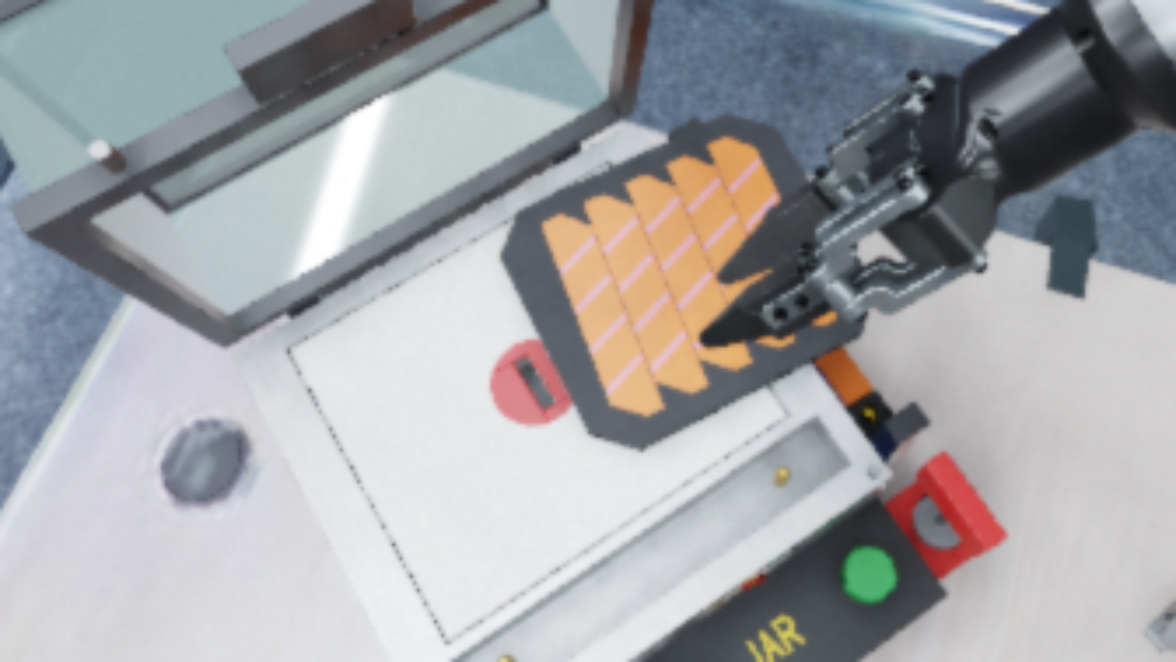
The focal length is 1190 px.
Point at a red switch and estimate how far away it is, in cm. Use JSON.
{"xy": [953, 499], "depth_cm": 50.9}
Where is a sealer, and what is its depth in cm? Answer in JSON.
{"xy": [358, 33], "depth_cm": 34.1}
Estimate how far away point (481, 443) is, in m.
0.517
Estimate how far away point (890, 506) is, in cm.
56.3
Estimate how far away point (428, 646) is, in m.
0.483
